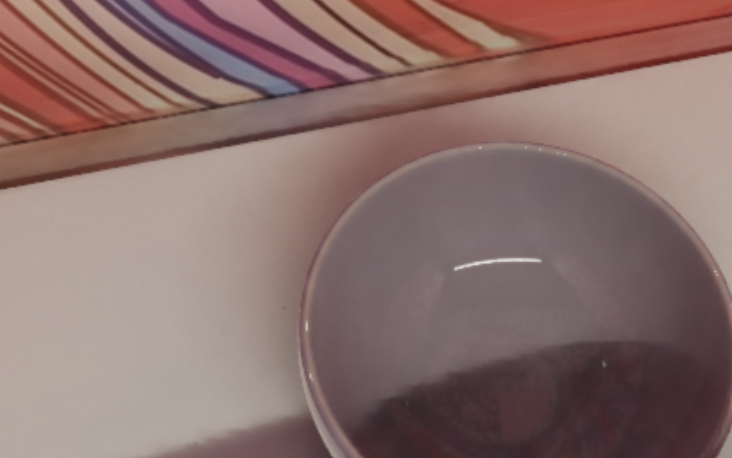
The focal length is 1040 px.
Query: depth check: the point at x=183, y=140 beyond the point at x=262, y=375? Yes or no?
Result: Yes.
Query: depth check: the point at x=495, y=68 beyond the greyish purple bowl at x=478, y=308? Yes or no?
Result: Yes.
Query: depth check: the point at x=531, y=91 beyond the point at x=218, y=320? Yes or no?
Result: Yes.
